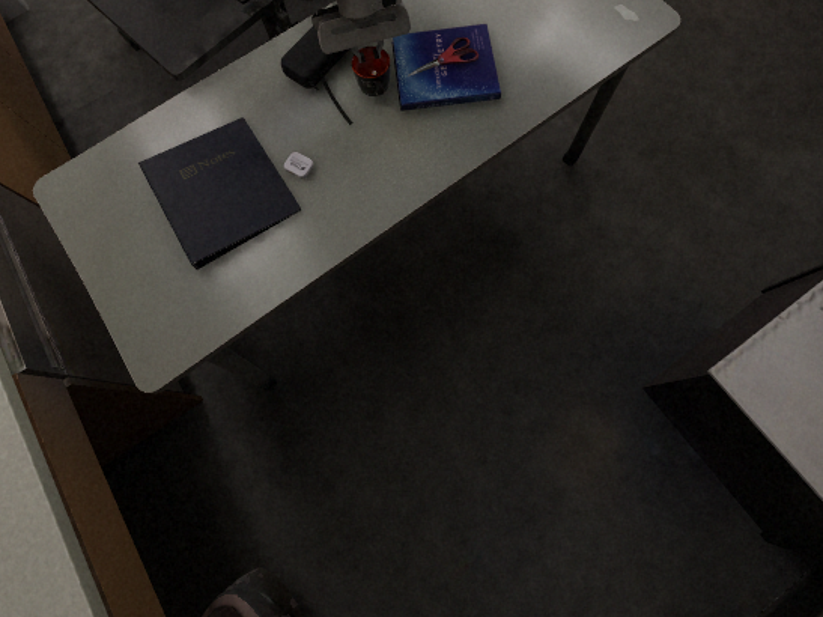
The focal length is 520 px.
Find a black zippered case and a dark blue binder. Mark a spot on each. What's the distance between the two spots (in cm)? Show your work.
Black zippered case: pixel (297, 66), depth ≈ 122.2 cm
Dark blue binder: pixel (241, 181), depth ≈ 117.1 cm
Gap across the image ≈ 29.9 cm
Depth gap = 122.2 − 117.1 = 5.1 cm
Distance = √(gap across the image² + depth gap²) = √(29.9² + 5.1²) = 30.3 cm
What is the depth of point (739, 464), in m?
1.399
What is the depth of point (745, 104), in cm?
200.8
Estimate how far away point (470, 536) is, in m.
1.561
